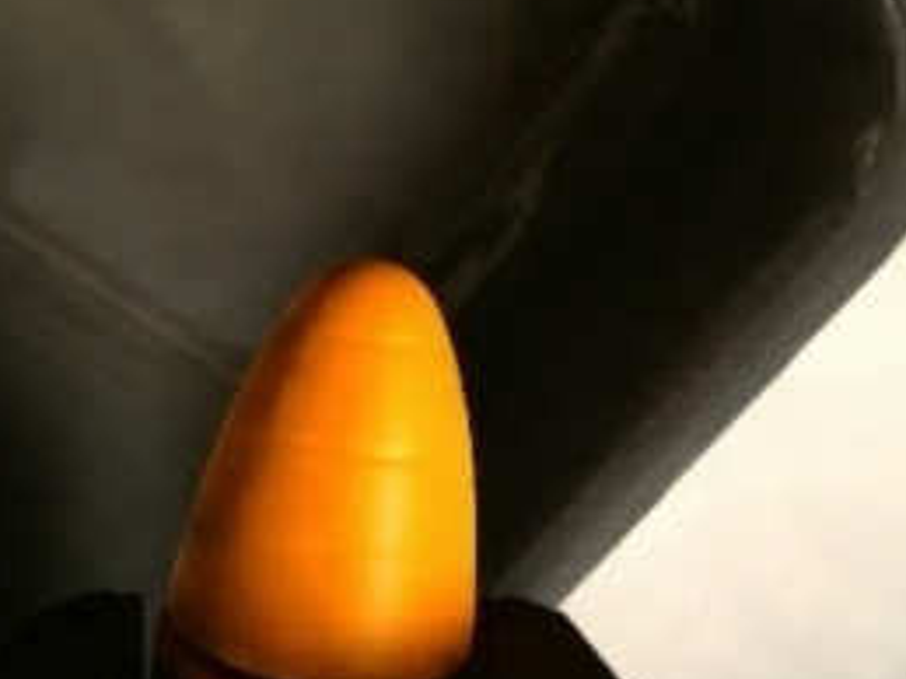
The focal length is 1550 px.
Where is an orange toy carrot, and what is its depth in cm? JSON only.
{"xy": [271, 558], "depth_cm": 16.8}
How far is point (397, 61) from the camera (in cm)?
26.4
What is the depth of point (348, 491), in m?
0.167
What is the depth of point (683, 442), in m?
0.213
